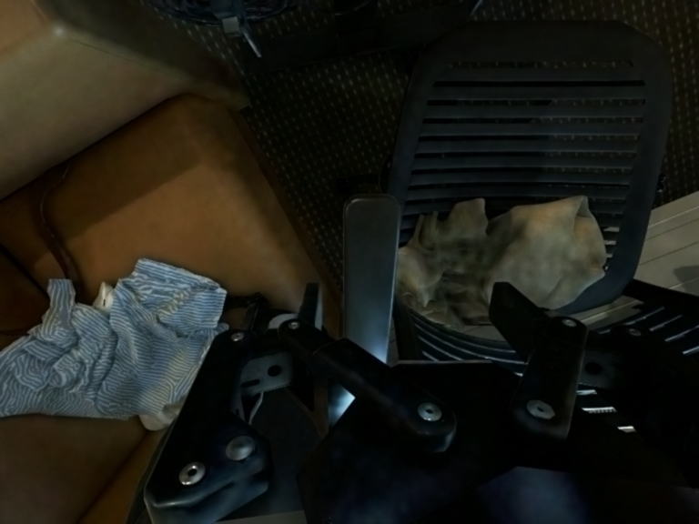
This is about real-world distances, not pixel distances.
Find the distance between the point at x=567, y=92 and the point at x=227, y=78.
0.646m.
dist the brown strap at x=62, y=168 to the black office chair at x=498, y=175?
0.755m.
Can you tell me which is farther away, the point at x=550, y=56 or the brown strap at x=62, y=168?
The brown strap at x=62, y=168.
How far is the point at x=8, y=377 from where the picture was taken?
0.526m.
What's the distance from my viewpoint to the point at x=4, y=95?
0.317m.
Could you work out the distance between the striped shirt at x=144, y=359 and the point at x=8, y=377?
0.197m.
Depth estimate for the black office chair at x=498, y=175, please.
0.549m.
